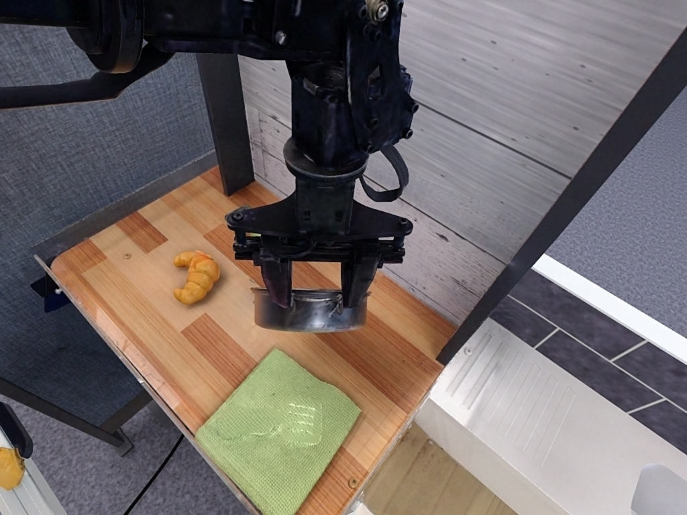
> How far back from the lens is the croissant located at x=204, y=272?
38.6cm
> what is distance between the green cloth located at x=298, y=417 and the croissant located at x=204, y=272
17.1cm
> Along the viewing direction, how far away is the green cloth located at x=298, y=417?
32.7cm
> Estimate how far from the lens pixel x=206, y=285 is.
38.5cm
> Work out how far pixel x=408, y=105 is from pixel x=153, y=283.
34.6cm
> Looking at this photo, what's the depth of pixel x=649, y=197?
148.5cm
